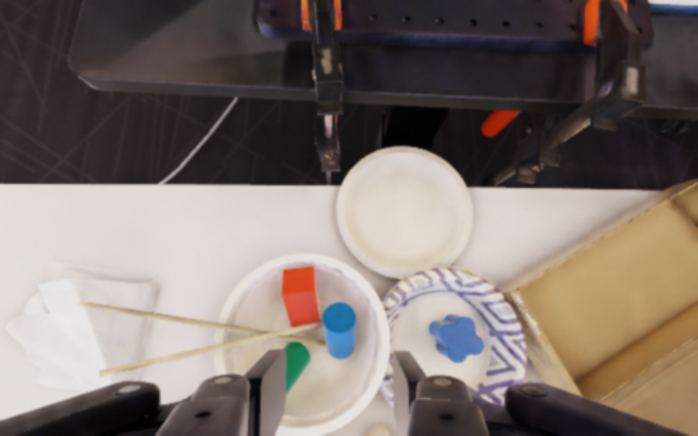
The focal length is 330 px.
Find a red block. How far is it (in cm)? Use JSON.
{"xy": [299, 300], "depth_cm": 30.0}
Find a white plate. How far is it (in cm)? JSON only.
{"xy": [387, 217], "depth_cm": 38.0}
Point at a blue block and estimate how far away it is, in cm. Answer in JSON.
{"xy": [334, 320], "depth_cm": 29.2}
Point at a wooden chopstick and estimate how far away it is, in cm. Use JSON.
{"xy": [303, 327], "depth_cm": 31.7}
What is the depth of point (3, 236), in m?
0.366
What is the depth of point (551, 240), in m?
0.382
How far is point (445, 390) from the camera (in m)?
0.075
